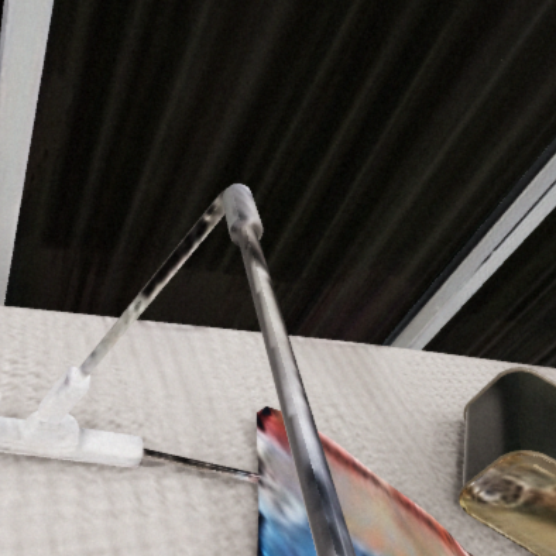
Estimate the true distance between the surface at <481, 421> and the surface at <539, 433>. Answer in inches.
1.7 in
How much distance lies between the surface at <305, 545> and the surface at <45, 448>, point to point (inches)?
4.5 in
The surface at <280, 470> to the surface at <395, 549>, how far (inches)?
2.3 in
